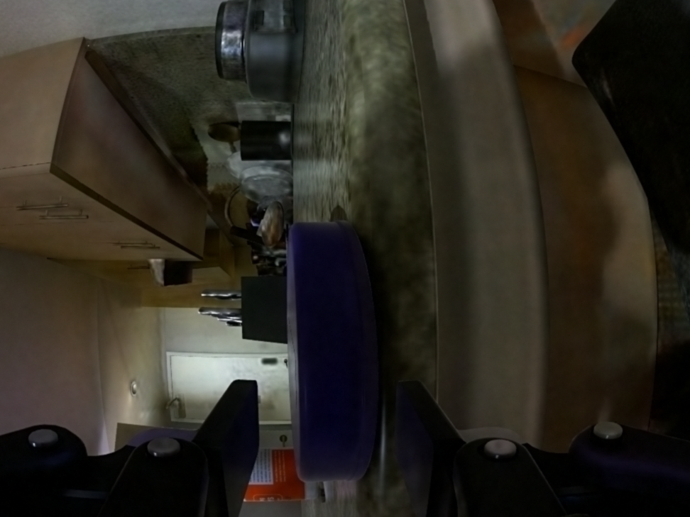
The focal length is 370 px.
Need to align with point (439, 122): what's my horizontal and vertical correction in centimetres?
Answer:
right by 4.9 and up by 10.2
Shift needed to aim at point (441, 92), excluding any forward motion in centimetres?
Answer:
right by 5.3 and up by 11.8
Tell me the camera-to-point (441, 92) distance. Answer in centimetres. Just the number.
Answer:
15.6
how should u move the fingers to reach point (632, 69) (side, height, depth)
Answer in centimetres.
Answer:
right by 32.5, up by 23.8 and forward by 16.4
